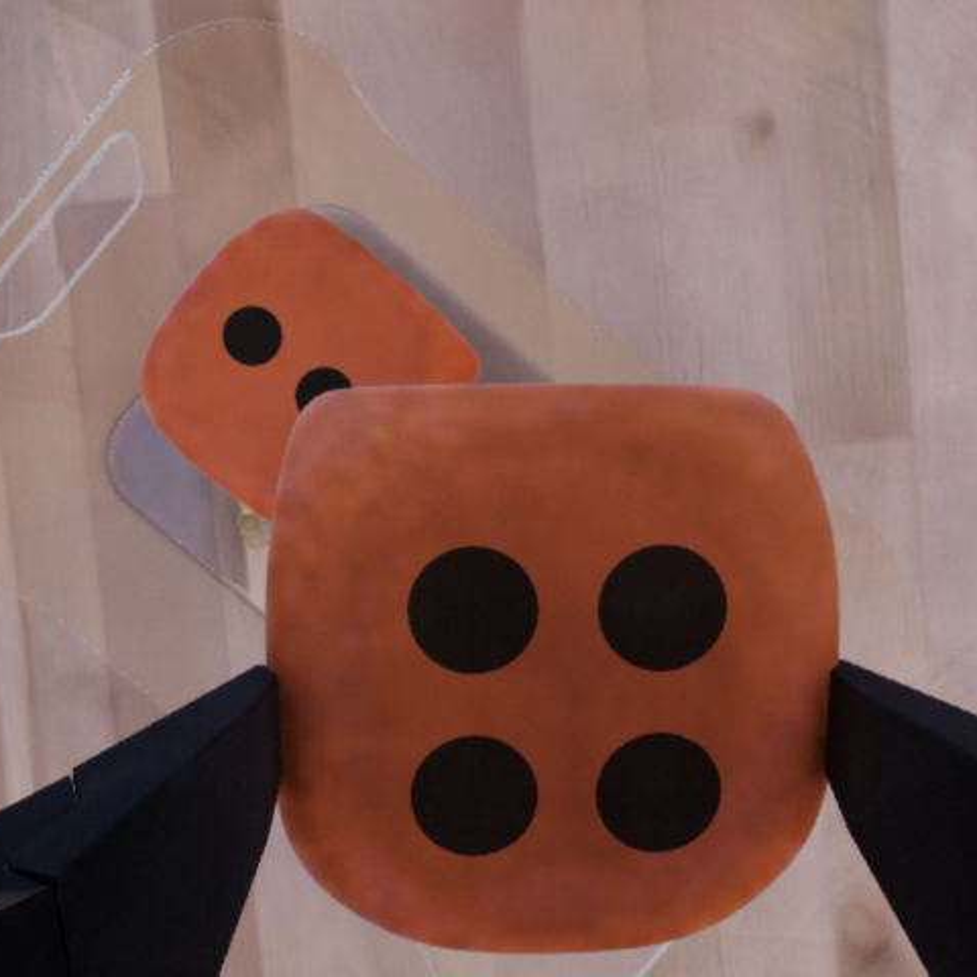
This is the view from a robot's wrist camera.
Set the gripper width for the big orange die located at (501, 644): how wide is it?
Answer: 7 cm.
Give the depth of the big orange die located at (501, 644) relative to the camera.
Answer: 10 cm.
